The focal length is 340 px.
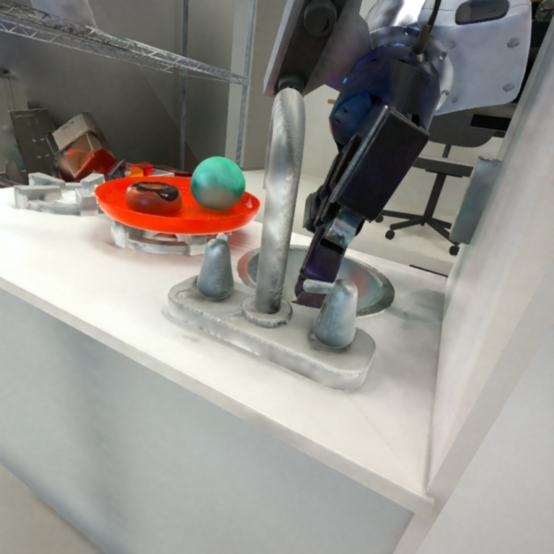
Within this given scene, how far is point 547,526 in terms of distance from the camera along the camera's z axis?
134 mm

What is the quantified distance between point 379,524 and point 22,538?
56.9 cm

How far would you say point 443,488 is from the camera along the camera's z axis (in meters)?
0.148

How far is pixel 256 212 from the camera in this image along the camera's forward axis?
38.5 cm

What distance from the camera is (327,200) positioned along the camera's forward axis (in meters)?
0.238

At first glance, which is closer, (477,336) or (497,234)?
(477,336)

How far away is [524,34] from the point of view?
21.4 centimetres

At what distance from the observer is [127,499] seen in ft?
1.080

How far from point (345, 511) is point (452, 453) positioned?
85mm

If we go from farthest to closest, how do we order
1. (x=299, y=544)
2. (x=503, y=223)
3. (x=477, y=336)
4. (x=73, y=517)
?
(x=73, y=517) → (x=299, y=544) → (x=503, y=223) → (x=477, y=336)

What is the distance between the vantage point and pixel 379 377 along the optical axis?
0.727 feet

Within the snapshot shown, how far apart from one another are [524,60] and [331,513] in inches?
12.45

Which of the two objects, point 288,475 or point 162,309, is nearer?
point 288,475

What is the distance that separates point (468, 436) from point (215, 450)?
0.161 m

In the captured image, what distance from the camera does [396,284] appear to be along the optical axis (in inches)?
14.17

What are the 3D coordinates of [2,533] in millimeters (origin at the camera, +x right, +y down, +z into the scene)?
(-394, 369, 484)

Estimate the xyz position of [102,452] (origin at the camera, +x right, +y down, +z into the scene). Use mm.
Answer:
(-164, 165, 316)

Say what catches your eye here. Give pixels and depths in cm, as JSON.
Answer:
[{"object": "toy tap knob", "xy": [339, 314], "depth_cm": 20.9}, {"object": "toy faucet", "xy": [257, 330], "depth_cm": 22.5}, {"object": "green toy", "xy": [221, 189], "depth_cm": 38.3}]
